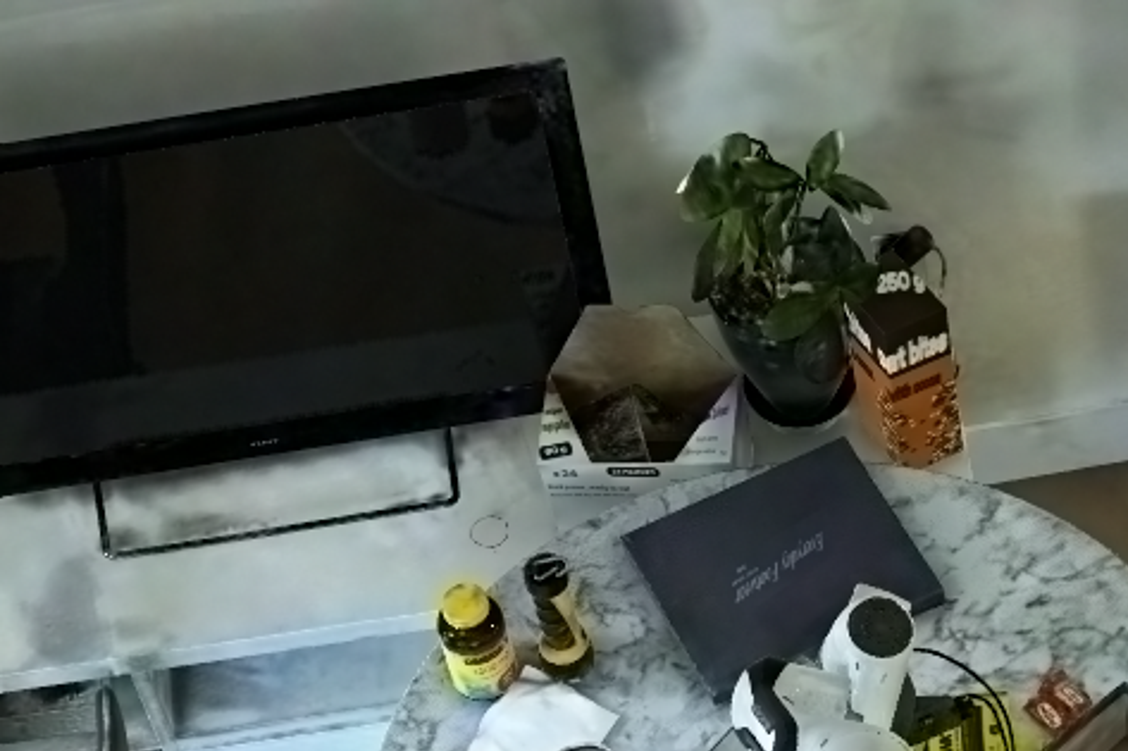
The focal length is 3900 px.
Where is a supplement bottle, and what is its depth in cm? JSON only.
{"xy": [480, 661], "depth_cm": 464.4}
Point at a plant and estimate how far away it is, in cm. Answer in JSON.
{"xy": [771, 261], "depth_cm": 494.1}
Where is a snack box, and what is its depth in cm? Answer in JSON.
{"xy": [883, 339], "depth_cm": 477.6}
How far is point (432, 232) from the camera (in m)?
4.815
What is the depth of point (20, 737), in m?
5.159
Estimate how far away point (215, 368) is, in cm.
495.7
